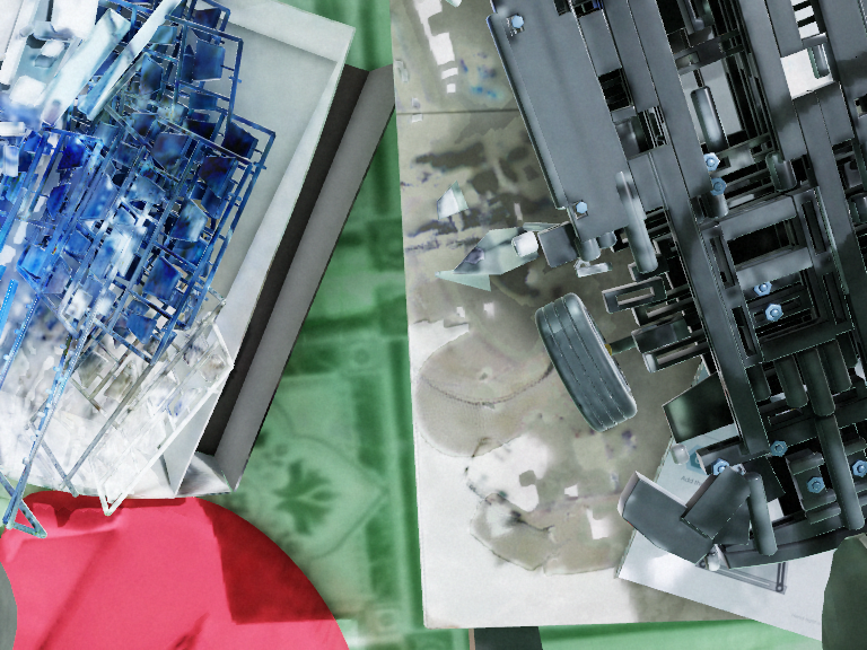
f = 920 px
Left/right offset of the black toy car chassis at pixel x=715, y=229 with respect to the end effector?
9.9 cm to the right

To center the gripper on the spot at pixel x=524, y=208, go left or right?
right

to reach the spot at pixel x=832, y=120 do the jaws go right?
yes

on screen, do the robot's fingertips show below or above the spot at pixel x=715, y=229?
below

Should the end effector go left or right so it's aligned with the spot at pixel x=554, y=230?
right

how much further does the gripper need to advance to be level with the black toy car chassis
~19.8 cm

